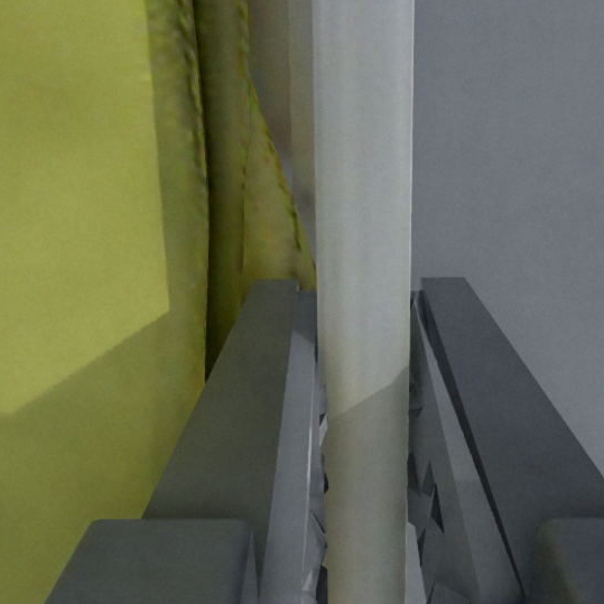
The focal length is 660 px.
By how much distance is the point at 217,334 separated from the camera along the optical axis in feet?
0.29

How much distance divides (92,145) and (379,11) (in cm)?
4.6

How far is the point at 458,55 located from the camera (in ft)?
0.39

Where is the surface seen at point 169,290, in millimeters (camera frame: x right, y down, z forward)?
(-16, -1, 82)

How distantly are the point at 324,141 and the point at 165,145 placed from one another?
0.04 m

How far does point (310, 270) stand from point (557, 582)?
66 mm

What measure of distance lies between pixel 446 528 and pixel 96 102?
0.07m

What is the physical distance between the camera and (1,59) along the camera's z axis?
8.1 cm

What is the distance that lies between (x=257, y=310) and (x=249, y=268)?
0.094ft

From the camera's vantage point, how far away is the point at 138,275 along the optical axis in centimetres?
8.3

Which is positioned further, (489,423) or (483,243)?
(483,243)

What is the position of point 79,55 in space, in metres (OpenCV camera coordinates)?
(-0.027, -0.029, 0.079)

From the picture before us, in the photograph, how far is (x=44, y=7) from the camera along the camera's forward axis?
0.08 m

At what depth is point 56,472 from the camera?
0.296 ft

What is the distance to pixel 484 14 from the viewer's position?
11.5 cm

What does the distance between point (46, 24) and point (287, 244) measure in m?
0.04

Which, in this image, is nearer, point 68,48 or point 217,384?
point 217,384

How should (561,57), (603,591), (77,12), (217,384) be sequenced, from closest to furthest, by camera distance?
1. (603,591)
2. (217,384)
3. (77,12)
4. (561,57)

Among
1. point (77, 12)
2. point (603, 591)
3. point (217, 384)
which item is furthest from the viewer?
point (77, 12)

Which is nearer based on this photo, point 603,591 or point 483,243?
point 603,591

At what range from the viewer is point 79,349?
0.282 feet

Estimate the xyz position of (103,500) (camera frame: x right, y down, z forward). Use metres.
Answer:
(-0.027, 0.027, 0.090)

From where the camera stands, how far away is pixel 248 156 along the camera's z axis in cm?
8.8
